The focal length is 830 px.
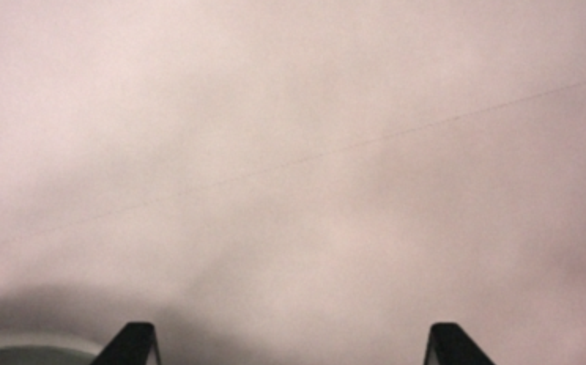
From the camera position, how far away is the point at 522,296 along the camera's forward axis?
0.212 m

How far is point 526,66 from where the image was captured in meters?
0.186

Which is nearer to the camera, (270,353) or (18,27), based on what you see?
(18,27)

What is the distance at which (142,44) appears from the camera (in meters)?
0.166

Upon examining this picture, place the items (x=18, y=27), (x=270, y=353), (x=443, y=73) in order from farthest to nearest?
(x=270, y=353) > (x=443, y=73) > (x=18, y=27)

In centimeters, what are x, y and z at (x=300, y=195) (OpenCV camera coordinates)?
(0.2, 0.3, 18.7)

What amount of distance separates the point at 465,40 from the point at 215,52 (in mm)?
54

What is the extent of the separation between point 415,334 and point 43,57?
0.111 meters

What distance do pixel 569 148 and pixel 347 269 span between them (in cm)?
6.0

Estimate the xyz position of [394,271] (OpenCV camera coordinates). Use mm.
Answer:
(24, 21, 201)

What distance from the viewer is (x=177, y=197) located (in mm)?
181

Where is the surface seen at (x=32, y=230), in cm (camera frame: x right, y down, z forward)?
(-5.5, 1.0, 17.7)

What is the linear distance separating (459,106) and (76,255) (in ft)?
0.297

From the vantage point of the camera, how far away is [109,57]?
16.6cm

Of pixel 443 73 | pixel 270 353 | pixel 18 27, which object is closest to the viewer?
pixel 18 27

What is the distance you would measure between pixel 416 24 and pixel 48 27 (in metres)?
0.075

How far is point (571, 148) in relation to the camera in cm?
19.7

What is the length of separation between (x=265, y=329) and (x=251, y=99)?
0.190ft

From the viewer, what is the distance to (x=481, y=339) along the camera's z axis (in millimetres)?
215

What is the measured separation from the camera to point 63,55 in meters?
0.164

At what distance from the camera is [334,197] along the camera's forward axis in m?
0.189

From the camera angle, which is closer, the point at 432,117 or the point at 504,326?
the point at 432,117

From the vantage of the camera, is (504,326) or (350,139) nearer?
(350,139)
